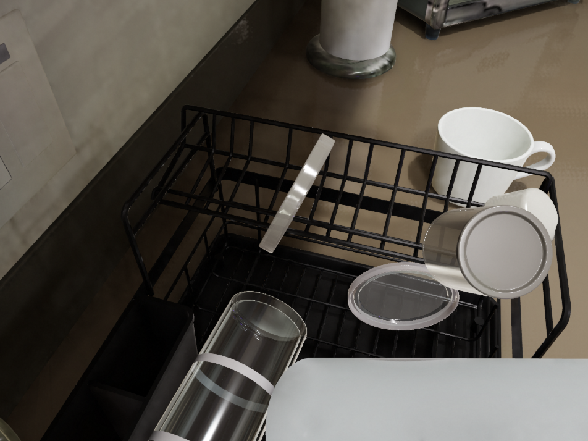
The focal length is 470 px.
Operator: which is nearer, the white paper towel roll located at 360,21 or the narrow whitish strip located at 275,235
Robot: the narrow whitish strip
Operator: Is the distance from the camera to the surface at 111,430 greater than the distance to the surface at 392,227?
Robot: no
Operator: Give me the difference in range between the black dish rack located at 317,277 and the surface at 377,414, the first being farther. Answer in mm.
Robot: 240 millimetres
Operator: Which is nearer to the camera, would you say: the surface at 480,332 or the surface at 328,133?
Robot: the surface at 328,133
